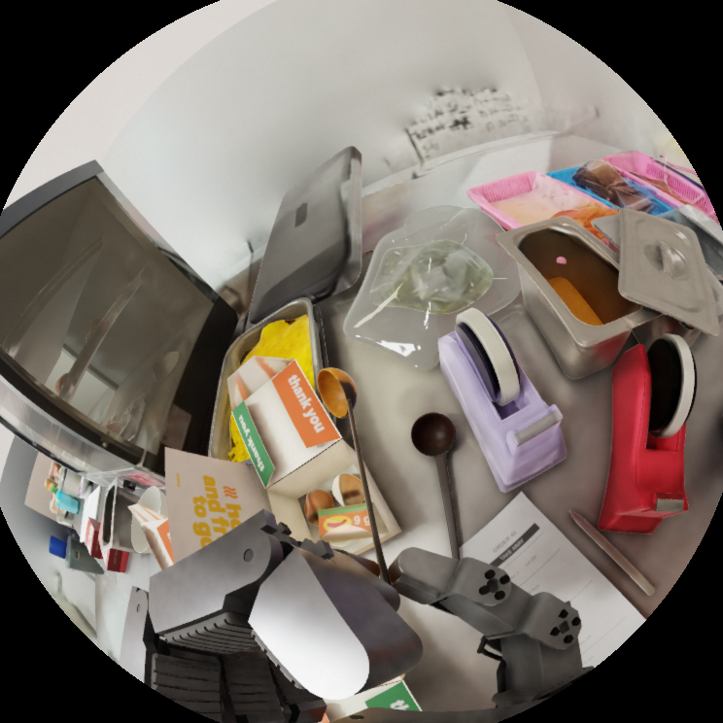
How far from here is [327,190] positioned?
0.557m

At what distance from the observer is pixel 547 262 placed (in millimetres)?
264

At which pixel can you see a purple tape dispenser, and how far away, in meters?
(507, 410), 0.236 meters

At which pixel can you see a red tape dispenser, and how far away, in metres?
[649,389], 0.124 metres

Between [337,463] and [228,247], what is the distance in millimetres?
1258

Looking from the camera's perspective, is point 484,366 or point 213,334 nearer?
point 484,366

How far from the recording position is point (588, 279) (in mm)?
218

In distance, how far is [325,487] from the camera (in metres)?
0.293

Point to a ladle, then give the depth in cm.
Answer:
(330, 384), 24.7 cm

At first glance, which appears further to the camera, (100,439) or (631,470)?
(100,439)

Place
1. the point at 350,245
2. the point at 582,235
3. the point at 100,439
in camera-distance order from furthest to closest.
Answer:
the point at 350,245 → the point at 100,439 → the point at 582,235

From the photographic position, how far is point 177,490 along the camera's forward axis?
0.193 m

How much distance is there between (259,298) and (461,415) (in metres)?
0.497

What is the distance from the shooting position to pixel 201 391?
18.90 inches

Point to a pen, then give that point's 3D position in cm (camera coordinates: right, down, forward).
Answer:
(597,534), at (20.3, 14.8, 12.9)

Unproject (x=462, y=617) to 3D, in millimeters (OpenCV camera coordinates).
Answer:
(44, 110, 71)

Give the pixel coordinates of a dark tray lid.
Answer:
(307, 214)

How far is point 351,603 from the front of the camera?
0.030 metres

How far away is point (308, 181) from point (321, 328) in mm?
561

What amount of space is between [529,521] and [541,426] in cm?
10.5

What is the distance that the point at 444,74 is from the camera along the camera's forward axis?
0.585m

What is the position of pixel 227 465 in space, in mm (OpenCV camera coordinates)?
(-158, 124, 271)
